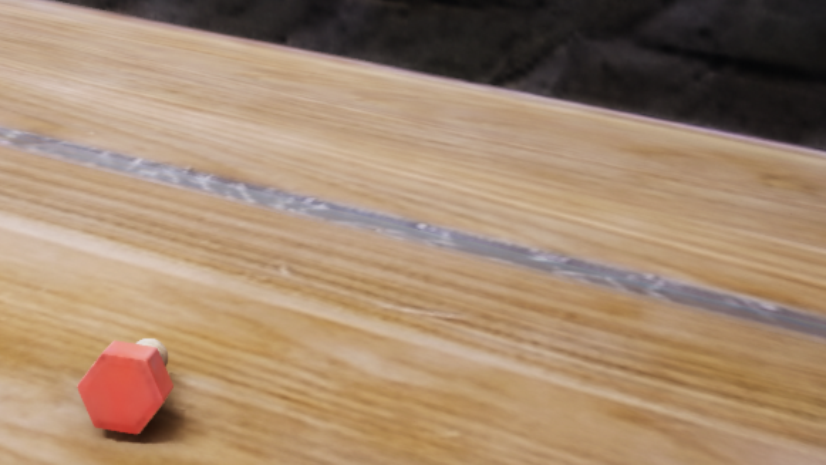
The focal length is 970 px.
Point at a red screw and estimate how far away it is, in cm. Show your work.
Pixel: (128, 401)
Edges: (96, 360), (159, 408)
Size in pixels = sqrt((159 - 96)**2 + (408 - 360)**2) = 79 px
True size ~ 2.2 cm
Depth = focal length * true size / size in pixels = 970 * 2.2 / 79 = 27.0 cm
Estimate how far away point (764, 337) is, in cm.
36.7
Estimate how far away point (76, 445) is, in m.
0.266
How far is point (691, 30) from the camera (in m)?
0.633
